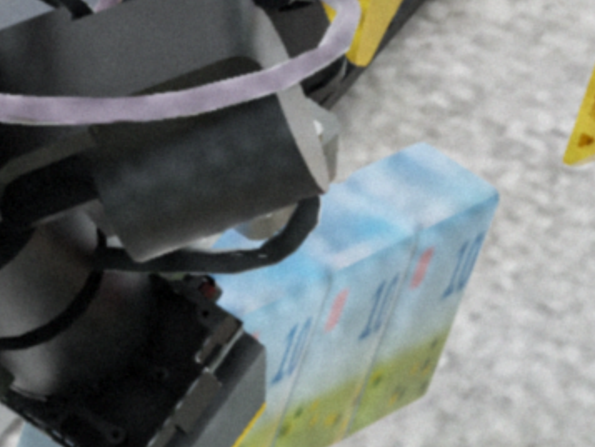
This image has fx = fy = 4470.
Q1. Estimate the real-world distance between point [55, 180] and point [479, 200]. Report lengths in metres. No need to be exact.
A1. About 0.3m.

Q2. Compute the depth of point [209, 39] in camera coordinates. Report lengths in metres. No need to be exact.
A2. The depth is 1.2m.

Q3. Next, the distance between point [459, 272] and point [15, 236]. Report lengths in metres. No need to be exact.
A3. It comes to 0.3m.

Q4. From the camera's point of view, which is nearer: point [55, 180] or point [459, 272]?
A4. Point [55, 180] is closer to the camera.

